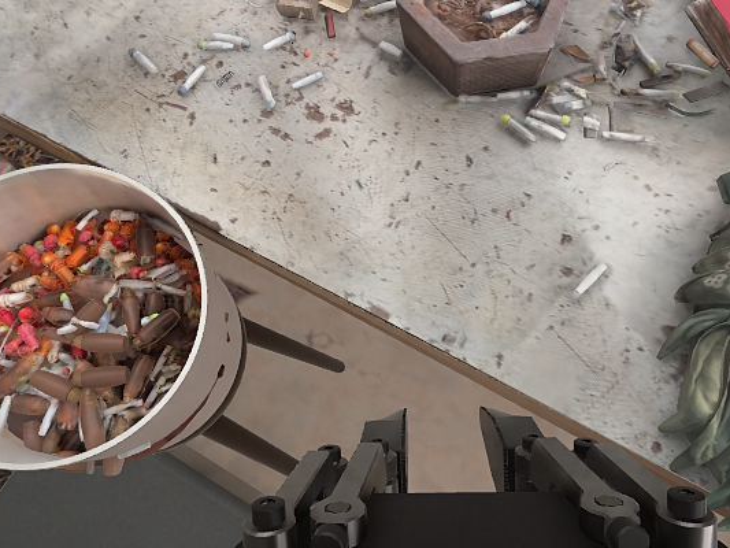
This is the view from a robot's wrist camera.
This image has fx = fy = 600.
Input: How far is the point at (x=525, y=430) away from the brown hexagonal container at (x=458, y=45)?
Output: 272 millimetres
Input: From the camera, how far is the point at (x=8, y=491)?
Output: 962 millimetres
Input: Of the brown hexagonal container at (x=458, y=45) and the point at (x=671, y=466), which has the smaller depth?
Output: The point at (x=671, y=466)
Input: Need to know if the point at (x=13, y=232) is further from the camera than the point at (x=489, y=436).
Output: Yes
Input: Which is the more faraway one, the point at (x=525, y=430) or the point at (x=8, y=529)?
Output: The point at (x=8, y=529)
